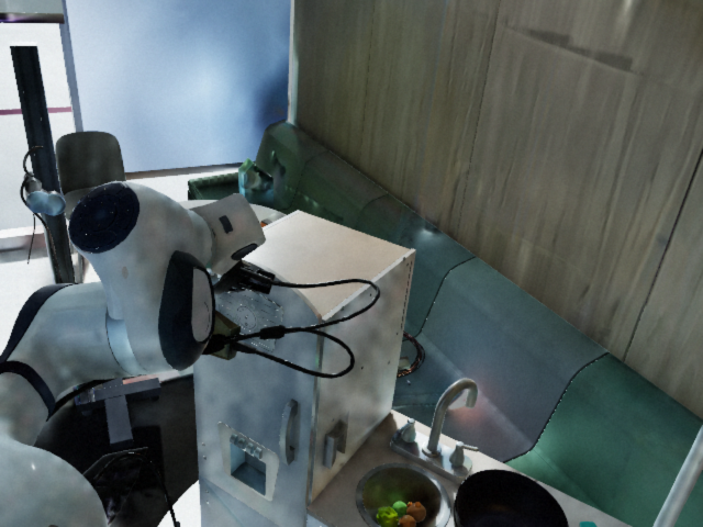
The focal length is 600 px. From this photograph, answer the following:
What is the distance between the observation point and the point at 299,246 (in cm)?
102.7

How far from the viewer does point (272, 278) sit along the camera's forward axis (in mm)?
760

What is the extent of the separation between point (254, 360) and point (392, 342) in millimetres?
284

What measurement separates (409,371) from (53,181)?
1.576 m

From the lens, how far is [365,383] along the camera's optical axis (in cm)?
105.4

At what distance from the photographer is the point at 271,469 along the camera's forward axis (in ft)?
3.346

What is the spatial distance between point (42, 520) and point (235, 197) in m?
0.391

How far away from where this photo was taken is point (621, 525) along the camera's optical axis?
103.3 centimetres

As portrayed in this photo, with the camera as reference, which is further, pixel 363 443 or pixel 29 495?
pixel 363 443

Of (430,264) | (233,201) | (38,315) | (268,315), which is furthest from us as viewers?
(430,264)

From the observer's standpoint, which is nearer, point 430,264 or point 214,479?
point 214,479

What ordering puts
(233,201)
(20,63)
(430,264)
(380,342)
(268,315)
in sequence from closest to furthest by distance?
(233,201)
(268,315)
(380,342)
(20,63)
(430,264)

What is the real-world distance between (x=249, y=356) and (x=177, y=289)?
41.8 centimetres

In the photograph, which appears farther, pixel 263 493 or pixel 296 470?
pixel 263 493

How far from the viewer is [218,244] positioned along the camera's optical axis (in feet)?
2.114

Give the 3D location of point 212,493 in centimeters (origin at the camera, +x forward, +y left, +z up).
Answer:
(116.3, 27.1, -44.8)

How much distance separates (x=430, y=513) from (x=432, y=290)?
1.697 metres

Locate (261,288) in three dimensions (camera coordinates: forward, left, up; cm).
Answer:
(75.5, 11.3, -3.1)

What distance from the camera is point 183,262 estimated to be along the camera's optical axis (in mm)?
552

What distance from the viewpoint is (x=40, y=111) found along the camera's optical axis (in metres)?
2.083

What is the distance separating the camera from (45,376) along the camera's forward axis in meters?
0.531

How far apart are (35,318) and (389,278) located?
566mm

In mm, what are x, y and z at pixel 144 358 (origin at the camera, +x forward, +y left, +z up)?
(533, 185, -85)
